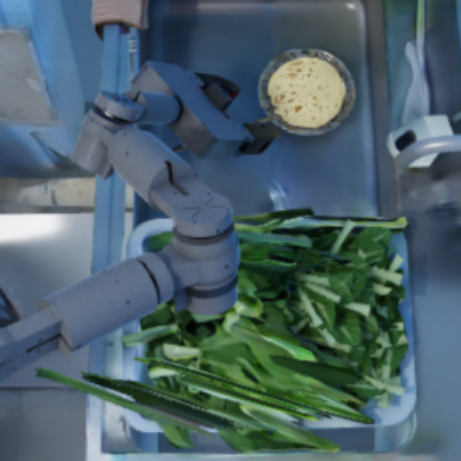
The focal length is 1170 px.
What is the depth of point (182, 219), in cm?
142.5
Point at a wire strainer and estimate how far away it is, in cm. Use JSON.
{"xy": [308, 133], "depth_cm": 212.8}
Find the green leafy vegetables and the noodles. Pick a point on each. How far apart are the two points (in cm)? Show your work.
Green leafy vegetables: pixel (316, 318), depth ~ 166.5 cm
Noodles: pixel (302, 96), depth ~ 212.3 cm
Gap in the image plane ~ 34.7 cm
Depth gap = 212.3 - 166.5 = 45.8 cm
Straight-line distance = sqrt(gap in the image plane**2 + depth gap**2) = sqrt(34.7**2 + 45.8**2) = 57.5 cm
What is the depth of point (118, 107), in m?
1.611
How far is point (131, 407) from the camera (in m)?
1.638
